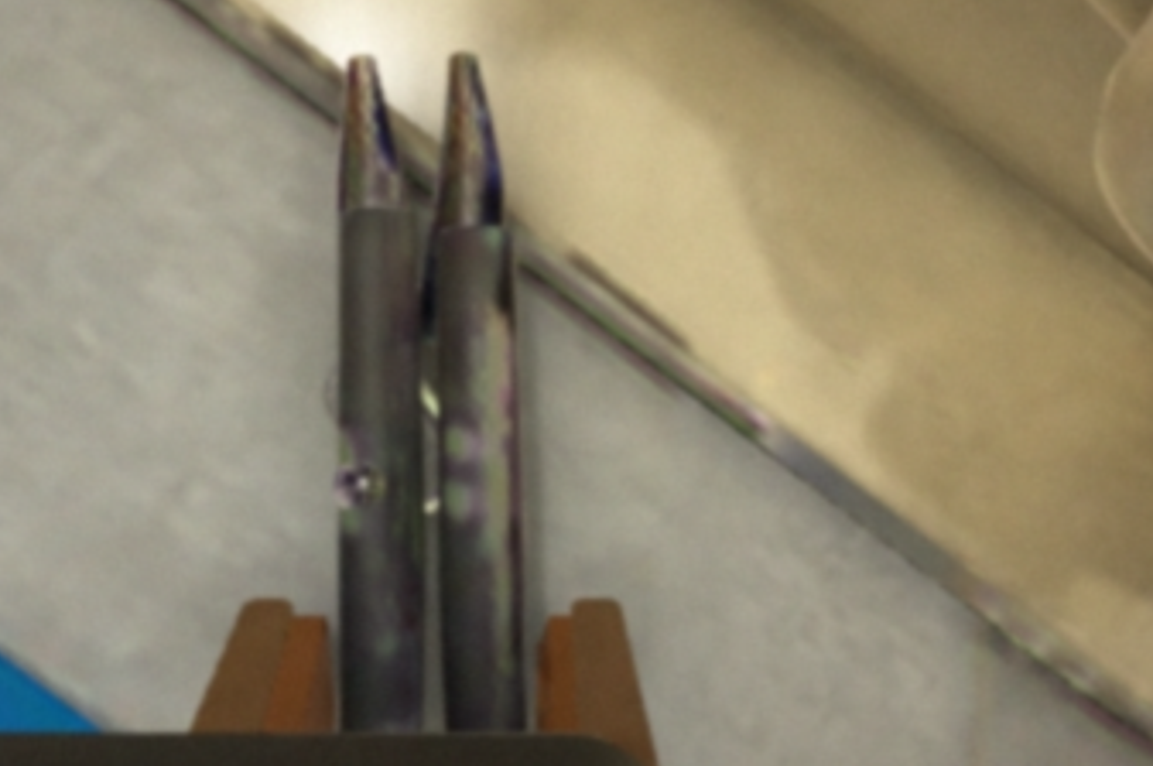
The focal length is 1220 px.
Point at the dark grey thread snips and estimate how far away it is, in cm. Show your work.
Pixel: (367, 203)
Endpoints: (339, 395), (519, 390)
Apparent size = √((519 − 339)² + (395 − 390)²) = 180 px
True size ≈ 1.6 cm
Depth = focal length × true size ÷ apparent size = 1220 × 1.6 ÷ 180 = 10.8 cm
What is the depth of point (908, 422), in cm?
13.4
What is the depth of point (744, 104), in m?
0.134
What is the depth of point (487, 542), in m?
0.109
